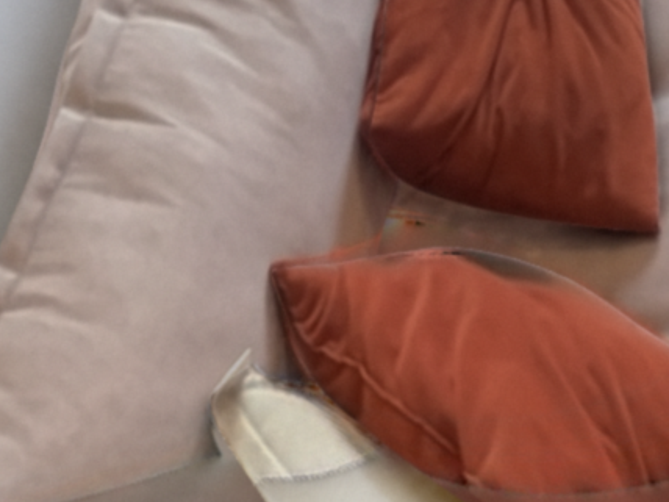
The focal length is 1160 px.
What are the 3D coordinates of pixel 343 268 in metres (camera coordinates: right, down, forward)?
(0.008, 0.017, 1.130)

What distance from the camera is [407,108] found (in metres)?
1.227

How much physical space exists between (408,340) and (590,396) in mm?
162

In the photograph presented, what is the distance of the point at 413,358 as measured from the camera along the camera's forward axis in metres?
1.031

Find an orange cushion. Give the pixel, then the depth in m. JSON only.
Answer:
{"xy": [480, 66], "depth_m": 1.280}

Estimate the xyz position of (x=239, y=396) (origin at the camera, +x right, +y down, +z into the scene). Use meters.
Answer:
(-0.083, 0.127, 1.020)

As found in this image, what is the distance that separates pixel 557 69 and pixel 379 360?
0.460m

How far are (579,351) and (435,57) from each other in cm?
37.1

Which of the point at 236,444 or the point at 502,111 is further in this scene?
the point at 502,111

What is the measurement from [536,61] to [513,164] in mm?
127

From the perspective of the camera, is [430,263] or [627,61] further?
[627,61]

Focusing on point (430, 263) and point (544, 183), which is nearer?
point (430, 263)

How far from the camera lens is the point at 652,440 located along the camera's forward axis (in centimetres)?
97.3

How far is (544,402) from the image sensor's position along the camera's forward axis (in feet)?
3.228

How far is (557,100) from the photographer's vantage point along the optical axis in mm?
1297

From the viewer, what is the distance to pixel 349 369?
103.5cm

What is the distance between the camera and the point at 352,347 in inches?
41.29

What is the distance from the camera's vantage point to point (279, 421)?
101.1 cm
